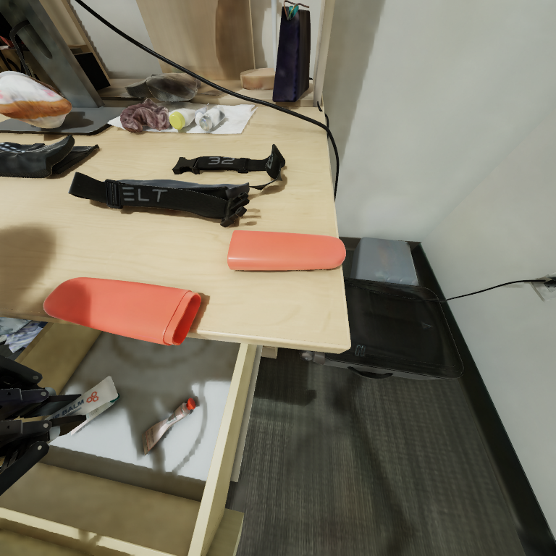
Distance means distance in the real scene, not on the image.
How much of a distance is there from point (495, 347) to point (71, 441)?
3.940 feet

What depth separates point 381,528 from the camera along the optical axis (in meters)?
0.548

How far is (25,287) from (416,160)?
108.8 cm

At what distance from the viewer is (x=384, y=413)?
0.702 m

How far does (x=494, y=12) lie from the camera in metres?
0.420

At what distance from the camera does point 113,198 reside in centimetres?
19.8

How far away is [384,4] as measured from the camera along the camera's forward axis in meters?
0.427

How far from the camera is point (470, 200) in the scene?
77.5 cm

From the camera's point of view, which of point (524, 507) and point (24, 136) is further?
point (524, 507)

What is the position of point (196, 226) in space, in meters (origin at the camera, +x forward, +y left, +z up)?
(0.198, 0.096, 0.061)

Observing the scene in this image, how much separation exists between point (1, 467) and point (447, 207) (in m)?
1.386

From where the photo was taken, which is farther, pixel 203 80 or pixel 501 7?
pixel 501 7

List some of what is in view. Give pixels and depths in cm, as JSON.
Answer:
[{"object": "small tube", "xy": [86, 401], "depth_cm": 19.7}, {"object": "black strap", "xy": [134, 192], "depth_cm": 19.6}, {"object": "red case", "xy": [110, 300], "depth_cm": 13.0}, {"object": "dark blue pouch", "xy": [291, 91], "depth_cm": 38.6}, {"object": "black pouch", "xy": [48, 156], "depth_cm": 24.7}]

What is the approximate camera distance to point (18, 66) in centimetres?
45.3

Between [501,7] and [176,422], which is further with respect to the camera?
[501,7]

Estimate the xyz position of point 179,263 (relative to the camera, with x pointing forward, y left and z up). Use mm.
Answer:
(170, 99, 15)

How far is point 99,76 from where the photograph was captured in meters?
0.487

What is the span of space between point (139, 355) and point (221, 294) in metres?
0.302
